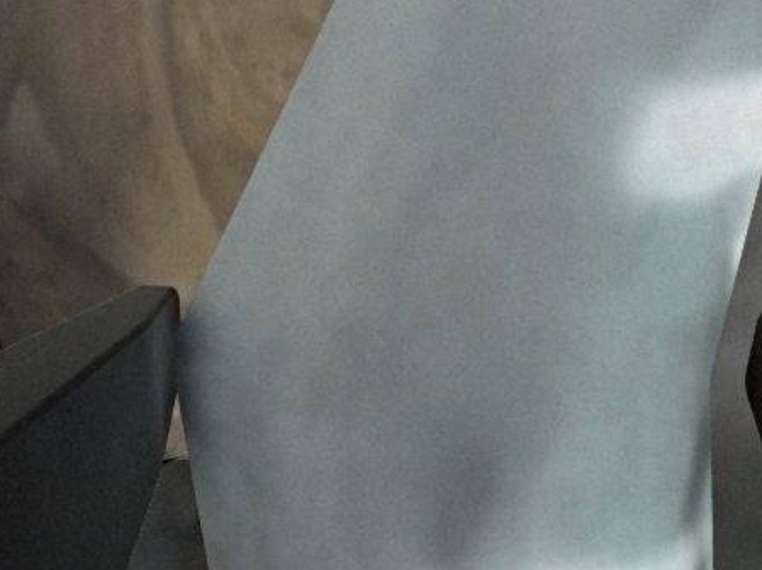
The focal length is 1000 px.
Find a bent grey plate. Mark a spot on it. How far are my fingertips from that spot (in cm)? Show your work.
Where the fingertips would meet: at (447, 341), depth ≈ 11.2 cm
Bent grey plate: at (511, 421), depth ≈ 10.4 cm
Ahead = object depth - fingertip depth = 10.4 - 11.2 = -0.8 cm
Right of the fingertips ≈ 0.6 cm
Down from the fingertips ≈ 0.8 cm
Total distance = sqrt(ahead^2 + right^2 + down^2) = sqrt((-0.8)^2 + 0.6^2 + 0.8^2) = 1.3 cm
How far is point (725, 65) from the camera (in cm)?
11.1
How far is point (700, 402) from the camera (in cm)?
11.1
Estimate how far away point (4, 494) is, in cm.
6.8
